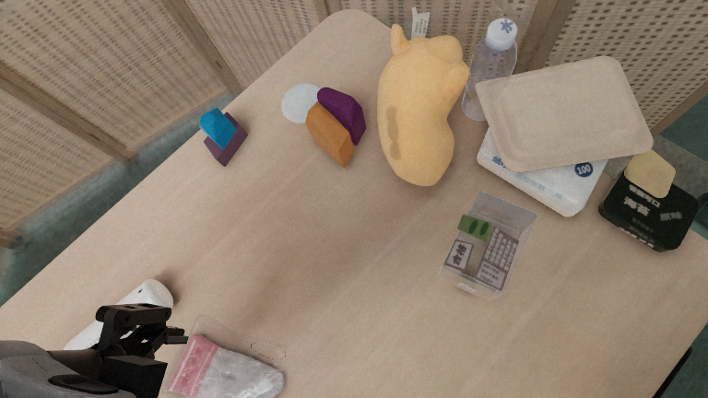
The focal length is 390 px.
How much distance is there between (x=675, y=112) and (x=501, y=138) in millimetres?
907

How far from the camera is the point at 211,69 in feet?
4.575

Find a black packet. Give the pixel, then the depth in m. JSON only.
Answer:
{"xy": [639, 193], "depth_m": 0.494}

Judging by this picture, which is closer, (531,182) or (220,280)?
(531,182)

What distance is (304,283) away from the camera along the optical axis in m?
0.538

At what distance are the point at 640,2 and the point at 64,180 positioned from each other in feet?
5.753

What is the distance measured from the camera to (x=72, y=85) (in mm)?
1190

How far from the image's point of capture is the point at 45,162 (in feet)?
4.353

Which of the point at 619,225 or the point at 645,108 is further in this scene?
the point at 645,108

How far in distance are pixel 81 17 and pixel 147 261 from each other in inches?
33.37

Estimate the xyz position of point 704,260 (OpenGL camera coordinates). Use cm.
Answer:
(42.6, -7.4, -48.0)

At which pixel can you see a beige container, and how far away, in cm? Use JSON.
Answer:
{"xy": [567, 108], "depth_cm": 48.9}

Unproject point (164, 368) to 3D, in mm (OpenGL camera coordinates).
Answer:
(-117, -105, -245)

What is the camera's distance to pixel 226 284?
1.812ft

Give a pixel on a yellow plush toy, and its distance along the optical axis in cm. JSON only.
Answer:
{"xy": [413, 95], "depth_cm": 52.1}

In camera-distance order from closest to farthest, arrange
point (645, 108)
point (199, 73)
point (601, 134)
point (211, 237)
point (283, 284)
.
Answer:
point (601, 134)
point (283, 284)
point (211, 237)
point (645, 108)
point (199, 73)

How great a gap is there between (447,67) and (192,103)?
1211 millimetres

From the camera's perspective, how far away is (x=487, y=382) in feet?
1.538

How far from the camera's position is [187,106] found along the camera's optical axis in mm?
1482

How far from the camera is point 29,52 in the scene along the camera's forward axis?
1.055 meters
